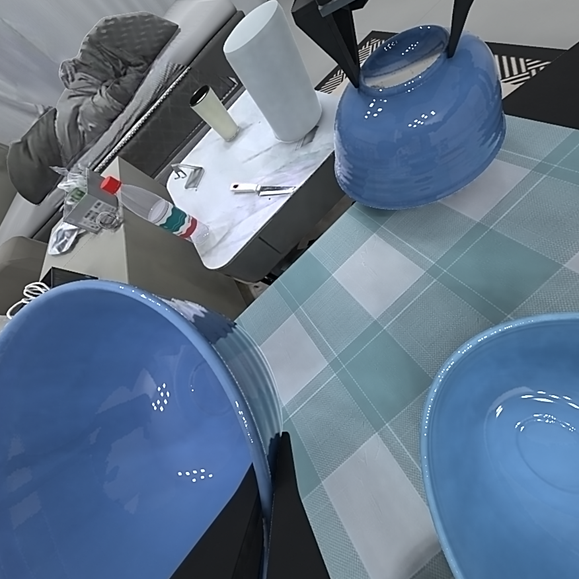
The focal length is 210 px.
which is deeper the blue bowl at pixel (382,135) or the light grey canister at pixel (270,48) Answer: light grey canister
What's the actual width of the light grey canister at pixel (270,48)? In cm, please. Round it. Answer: 14
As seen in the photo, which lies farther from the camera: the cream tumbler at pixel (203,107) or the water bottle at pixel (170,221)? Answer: cream tumbler
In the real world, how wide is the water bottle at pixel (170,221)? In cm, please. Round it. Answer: 6
